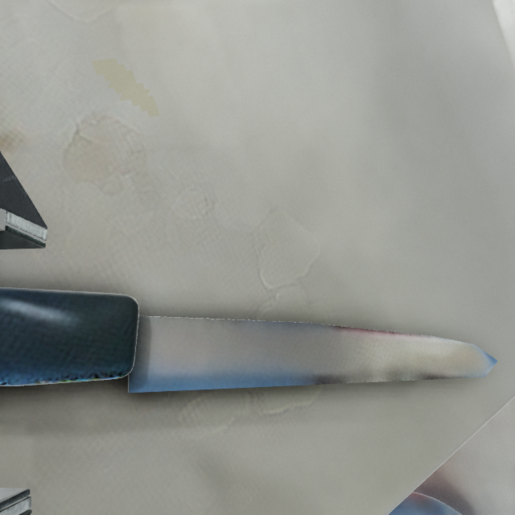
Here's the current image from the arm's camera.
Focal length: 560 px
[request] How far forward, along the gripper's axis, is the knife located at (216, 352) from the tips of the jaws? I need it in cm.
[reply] 10.4
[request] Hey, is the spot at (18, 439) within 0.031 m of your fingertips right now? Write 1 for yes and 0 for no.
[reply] 0
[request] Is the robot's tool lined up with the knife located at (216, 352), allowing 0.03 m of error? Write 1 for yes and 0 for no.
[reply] 0
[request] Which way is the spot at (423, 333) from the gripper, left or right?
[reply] right
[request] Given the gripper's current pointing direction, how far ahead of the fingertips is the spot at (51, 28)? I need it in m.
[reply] 0.065
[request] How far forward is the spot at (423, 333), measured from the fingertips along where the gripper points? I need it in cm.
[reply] 22.0
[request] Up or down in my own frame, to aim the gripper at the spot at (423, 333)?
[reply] up
